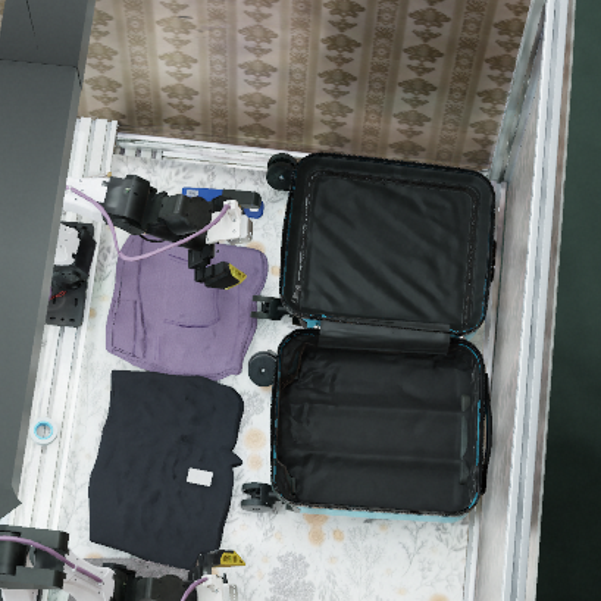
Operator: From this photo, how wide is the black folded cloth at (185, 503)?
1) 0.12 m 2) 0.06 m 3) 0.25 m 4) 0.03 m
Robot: 3
